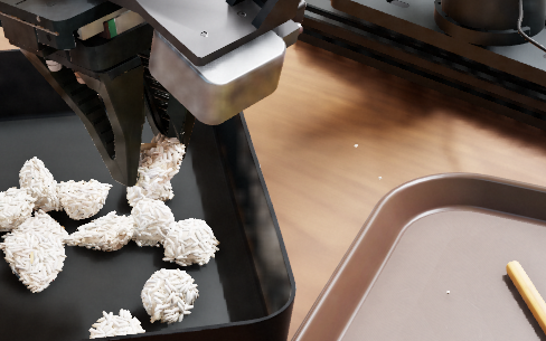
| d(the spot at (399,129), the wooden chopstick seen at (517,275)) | 16.0 cm |
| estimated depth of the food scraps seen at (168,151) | 69.7 cm |
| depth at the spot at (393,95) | 92.3 cm |
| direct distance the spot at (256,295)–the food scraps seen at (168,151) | 10.1 cm |
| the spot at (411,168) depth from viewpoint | 85.7 cm |
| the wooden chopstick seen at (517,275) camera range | 75.8 cm |
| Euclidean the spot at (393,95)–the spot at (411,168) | 7.9 cm |
